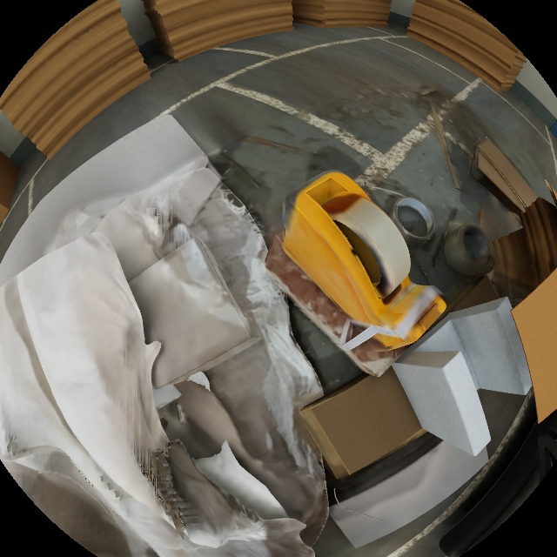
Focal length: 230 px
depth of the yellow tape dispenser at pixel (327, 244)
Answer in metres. 0.186 meters
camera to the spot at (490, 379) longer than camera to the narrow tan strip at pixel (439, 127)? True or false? false
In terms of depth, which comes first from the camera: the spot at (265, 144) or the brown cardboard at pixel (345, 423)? the brown cardboard at pixel (345, 423)
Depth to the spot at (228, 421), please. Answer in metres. 0.280 meters
